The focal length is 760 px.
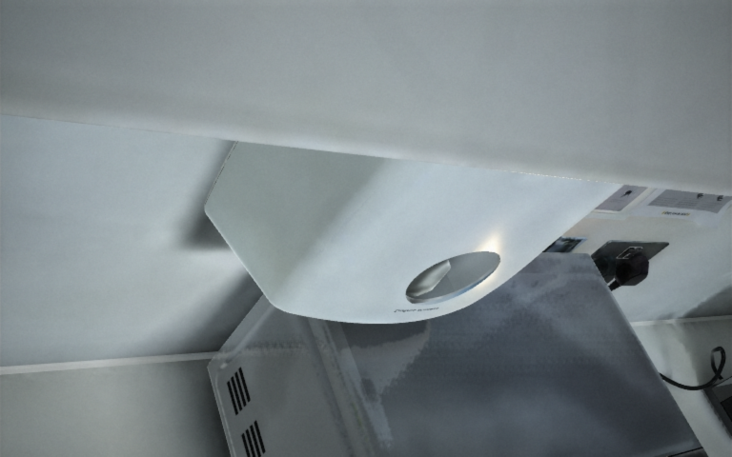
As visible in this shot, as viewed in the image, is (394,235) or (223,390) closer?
(394,235)

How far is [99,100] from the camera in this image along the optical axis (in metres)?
0.114

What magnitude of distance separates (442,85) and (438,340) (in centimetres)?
58.6

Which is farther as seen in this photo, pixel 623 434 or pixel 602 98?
pixel 623 434

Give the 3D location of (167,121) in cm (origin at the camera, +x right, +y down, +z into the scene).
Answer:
(-3.2, -1.7, 12.3)

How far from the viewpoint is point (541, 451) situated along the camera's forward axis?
69.1 centimetres

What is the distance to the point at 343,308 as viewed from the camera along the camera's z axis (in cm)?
58.5

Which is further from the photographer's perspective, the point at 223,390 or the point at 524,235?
the point at 223,390

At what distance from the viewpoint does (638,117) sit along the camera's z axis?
0.176m

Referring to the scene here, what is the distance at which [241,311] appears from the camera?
820mm

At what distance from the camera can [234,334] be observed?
785 mm

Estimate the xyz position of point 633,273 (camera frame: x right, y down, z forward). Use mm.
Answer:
(385, 65, 1093)

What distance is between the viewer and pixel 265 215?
56.4 cm

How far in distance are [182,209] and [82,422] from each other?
0.897ft

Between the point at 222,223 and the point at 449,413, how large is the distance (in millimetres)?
255

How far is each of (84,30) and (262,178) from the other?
0.460 metres

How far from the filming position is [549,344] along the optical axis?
2.605ft
